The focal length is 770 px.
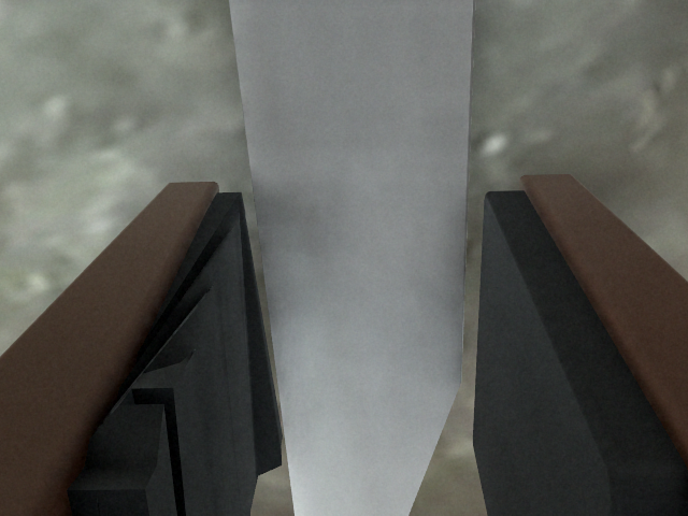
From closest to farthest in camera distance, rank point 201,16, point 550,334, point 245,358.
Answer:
point 550,334 < point 245,358 < point 201,16

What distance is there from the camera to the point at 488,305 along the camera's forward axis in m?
0.061

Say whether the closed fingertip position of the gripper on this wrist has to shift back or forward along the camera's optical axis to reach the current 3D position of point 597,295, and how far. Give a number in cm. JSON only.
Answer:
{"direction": "back", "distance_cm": 2.5}

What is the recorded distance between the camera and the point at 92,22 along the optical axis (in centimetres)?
9.3

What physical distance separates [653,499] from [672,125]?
7.9 cm

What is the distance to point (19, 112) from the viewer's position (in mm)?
100

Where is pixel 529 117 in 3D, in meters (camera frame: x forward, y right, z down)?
(0.099, 0.024, -0.018)

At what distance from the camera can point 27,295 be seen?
115 mm

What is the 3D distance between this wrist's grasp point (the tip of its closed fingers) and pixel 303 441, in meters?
0.021

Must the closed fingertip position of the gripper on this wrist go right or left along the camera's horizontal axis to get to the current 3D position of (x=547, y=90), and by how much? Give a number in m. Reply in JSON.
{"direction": "right", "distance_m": 0.023}

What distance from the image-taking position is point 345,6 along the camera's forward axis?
58mm

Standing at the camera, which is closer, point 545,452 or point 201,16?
point 545,452

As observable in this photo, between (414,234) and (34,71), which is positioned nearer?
(414,234)

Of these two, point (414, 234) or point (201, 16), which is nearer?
point (414, 234)

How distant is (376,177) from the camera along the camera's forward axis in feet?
0.215

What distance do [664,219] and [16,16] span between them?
0.288 feet

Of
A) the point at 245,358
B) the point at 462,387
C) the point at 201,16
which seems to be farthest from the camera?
the point at 462,387

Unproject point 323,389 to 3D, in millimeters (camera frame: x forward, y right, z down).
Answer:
(78, -2, 13)

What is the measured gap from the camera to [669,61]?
9.5 cm

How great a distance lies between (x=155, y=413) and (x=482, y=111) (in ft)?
0.242

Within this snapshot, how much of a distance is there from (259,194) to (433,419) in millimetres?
31

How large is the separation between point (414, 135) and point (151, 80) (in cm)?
4.7

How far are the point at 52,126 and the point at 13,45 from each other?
11 mm

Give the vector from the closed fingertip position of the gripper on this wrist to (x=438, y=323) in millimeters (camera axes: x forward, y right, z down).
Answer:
(5, 7, 0)

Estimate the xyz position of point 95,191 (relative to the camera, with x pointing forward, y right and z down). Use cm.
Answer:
(10.6, -3.4, -0.9)

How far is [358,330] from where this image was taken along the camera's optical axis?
0.074 meters

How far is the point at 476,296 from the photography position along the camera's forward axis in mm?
114
